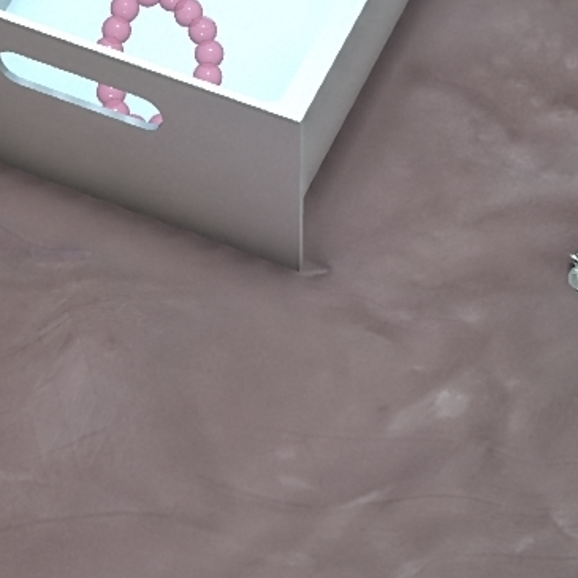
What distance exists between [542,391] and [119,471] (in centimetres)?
16.1

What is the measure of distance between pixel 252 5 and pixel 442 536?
0.26 metres

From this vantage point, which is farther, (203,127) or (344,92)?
(344,92)

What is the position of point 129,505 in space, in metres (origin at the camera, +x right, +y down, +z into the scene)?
(-0.058, 0.079, 0.948)

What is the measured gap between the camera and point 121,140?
99.5 centimetres

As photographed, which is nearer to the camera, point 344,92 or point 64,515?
point 64,515

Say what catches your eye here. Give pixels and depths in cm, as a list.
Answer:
- pink bead bracelet (184, 11): 106.7 cm

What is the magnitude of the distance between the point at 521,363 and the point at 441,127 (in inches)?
4.69

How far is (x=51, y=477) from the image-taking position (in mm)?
952

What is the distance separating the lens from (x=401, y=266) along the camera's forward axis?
1.01 meters

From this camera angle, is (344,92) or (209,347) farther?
(344,92)

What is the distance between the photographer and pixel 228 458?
0.96m

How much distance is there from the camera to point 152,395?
95.5 centimetres

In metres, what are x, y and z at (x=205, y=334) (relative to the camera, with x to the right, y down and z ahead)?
(-0.031, 0.017, 0.968)

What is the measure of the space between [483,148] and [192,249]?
0.13 meters

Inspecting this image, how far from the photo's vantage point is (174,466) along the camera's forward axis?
0.96 meters

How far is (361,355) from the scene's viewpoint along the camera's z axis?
98.4cm

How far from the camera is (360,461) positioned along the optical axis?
0.96 meters
